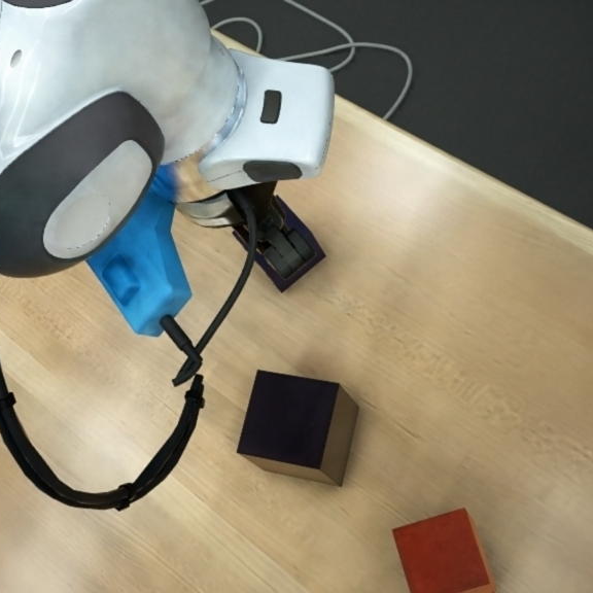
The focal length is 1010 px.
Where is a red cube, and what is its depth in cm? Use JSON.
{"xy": [461, 558], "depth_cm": 64.8}
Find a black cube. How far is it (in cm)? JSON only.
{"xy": [315, 443], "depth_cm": 73.6}
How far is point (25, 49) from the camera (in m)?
0.461
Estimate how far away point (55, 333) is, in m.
0.930
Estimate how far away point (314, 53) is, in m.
2.147
